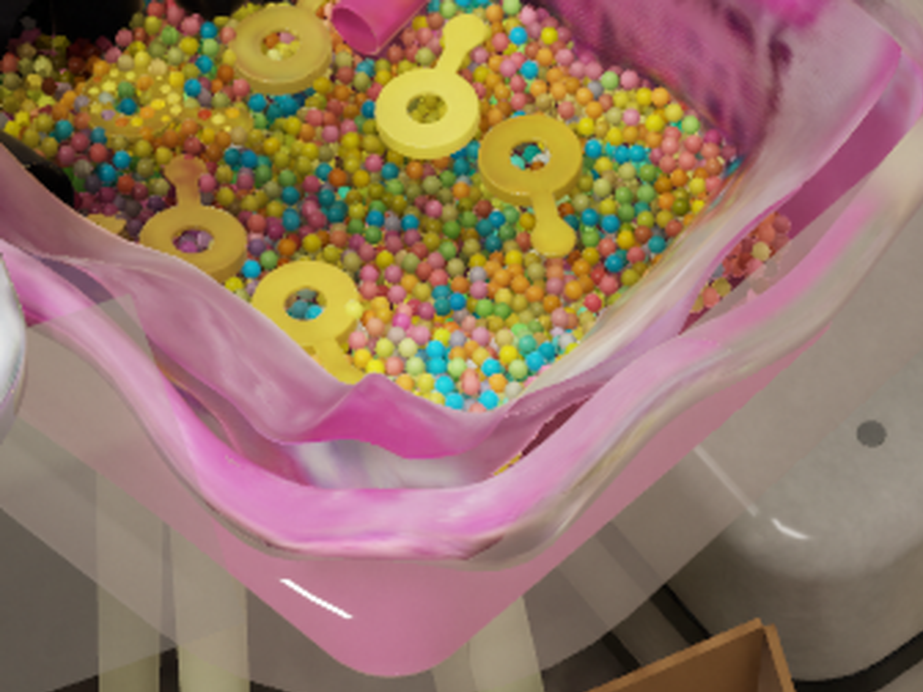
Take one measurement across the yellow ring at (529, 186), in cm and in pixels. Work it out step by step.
Real span ≈ 2.7 cm
Endpoints: (486, 186), (574, 186)
Span in the image = 574 - 486 = 88 px
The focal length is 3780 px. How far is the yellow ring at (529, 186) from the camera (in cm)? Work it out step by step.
Distance from the camera = focal length · real span / span in the image = 3780 · 2.7 / 88 = 116.0 cm
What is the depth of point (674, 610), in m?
1.59
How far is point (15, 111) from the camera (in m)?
1.20
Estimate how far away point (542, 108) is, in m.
1.20
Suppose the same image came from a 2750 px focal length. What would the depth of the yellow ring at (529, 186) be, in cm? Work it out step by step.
Distance from the camera = focal length · real span / span in the image = 2750 · 2.7 / 88 = 84.4 cm
